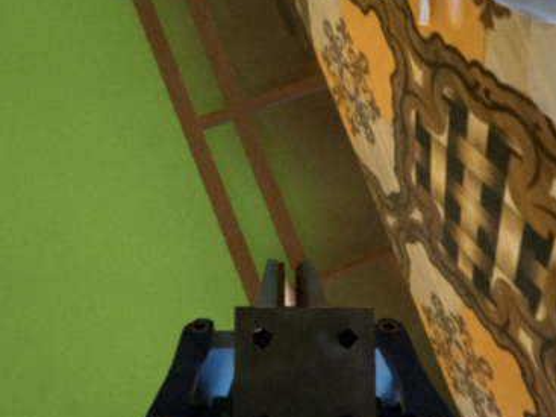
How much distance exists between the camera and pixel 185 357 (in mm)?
146

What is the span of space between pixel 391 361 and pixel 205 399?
0.203ft

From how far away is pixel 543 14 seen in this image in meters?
0.200

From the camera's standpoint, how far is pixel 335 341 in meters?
0.097

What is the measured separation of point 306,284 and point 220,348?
5.1 centimetres

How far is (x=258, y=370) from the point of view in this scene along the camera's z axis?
0.096 metres

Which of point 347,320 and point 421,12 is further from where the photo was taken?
point 421,12

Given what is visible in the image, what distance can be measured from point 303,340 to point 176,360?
61 mm

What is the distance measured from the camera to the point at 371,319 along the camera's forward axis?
97 millimetres

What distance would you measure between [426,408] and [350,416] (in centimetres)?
4.0

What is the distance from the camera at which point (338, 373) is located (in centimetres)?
9.6

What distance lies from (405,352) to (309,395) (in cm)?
6.0

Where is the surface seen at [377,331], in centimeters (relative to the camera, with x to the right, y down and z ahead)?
(3.1, 3.8, 15.7)

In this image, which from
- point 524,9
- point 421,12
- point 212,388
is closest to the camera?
point 212,388

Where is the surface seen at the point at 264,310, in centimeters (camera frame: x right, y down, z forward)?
(-0.3, 2.0, 9.7)

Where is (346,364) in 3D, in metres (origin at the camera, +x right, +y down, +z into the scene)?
(0.013, 0.030, 0.096)

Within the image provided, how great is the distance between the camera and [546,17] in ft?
0.654

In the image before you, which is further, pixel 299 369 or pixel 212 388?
pixel 212 388

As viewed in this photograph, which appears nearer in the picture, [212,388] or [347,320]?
[347,320]

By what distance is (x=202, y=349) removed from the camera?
0.500 feet

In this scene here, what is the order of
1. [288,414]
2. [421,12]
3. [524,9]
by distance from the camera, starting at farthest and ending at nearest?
1. [421,12]
2. [524,9]
3. [288,414]

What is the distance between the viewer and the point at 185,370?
139 mm
